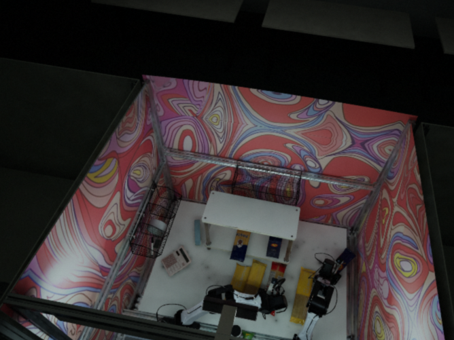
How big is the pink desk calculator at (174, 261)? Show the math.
Physical size ≈ 14.6 cm
Endpoints: (165, 268), (187, 253)
Apparent size = √((187 − 165)² + (268 − 253)²) = 27 px
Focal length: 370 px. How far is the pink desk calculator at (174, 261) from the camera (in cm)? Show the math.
Depth = focal length × physical size / apparent size = 370 × 14.6 / 27 = 200.1 cm
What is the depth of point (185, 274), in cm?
207.7
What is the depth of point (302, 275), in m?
2.09
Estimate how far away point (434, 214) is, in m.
1.34
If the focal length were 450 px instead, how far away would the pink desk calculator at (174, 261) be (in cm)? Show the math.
Depth = focal length × physical size / apparent size = 450 × 14.6 / 27 = 243.3 cm
